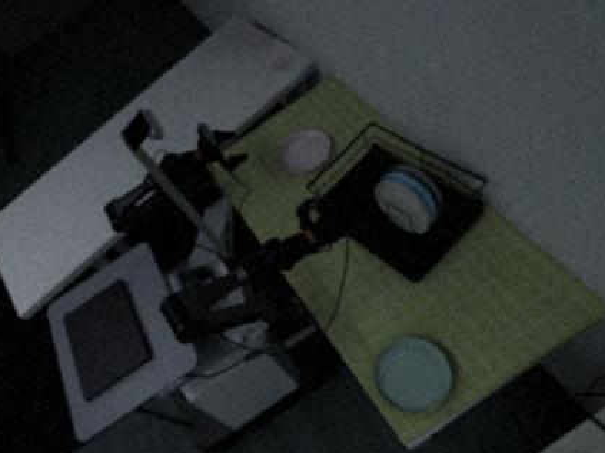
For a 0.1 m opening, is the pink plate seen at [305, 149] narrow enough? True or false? false
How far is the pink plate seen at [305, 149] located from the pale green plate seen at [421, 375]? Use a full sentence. The pink plate seen at [305, 149] and the pale green plate seen at [421, 375] sit about 0.9 m from each other.
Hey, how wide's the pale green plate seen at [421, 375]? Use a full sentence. Edge to edge, the pale green plate seen at [421, 375] spans about 0.2 m.
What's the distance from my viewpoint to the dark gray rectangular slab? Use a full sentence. The distance from the camera to the dark gray rectangular slab is 1.3 m.
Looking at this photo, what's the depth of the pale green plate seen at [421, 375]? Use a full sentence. The camera is separated from the pale green plate seen at [421, 375] by 1.0 m.
